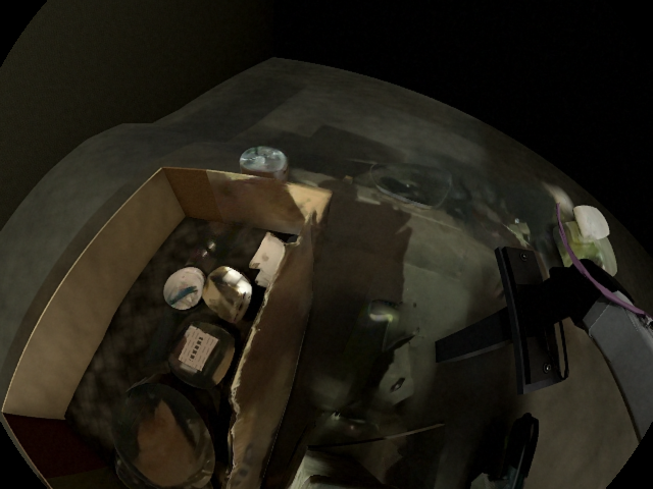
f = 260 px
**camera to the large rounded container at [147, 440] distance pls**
The large rounded container at [147, 440] lies at roughly 9 in from the camera.

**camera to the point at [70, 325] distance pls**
The point at [70, 325] lies at roughly 11 in from the camera.

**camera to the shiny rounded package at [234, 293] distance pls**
The shiny rounded package at [234, 293] lies at roughly 17 in from the camera.

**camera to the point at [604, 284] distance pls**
The point at [604, 284] lies at roughly 6 in from the camera.

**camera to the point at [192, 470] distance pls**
The point at [192, 470] lies at roughly 9 in from the camera.

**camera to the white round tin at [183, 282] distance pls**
The white round tin at [183, 282] lies at roughly 18 in from the camera.

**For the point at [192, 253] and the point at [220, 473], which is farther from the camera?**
Looking at the point at [192, 253] and the point at [220, 473], the one further back is the point at [192, 253].

